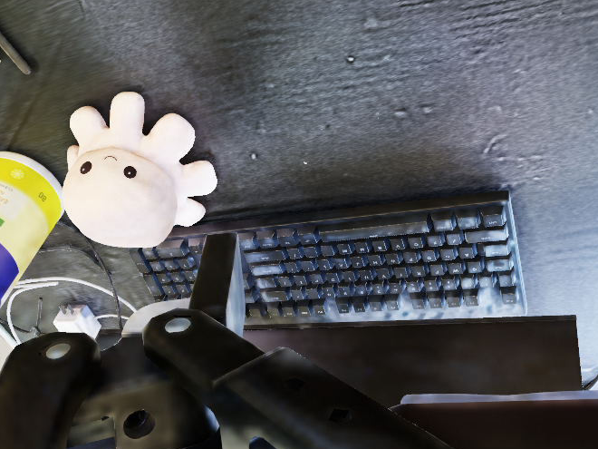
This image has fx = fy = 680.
Question: As seen in the photo, which lies farther from the camera: pixel (48,321) or the thin pen at (2,43)?
Answer: Pixel (48,321).

Question: What's the distance from my viewpoint to the wipes canister at (10,198) (cm)?
Answer: 72.7 cm.

Question: Camera-to-pixel (373,304) range (cm)?
Answer: 76.5 cm.

Question: What depth would a depth sensor at the camera report for pixel (593,289) (cm)?
Answer: 74.4 cm.

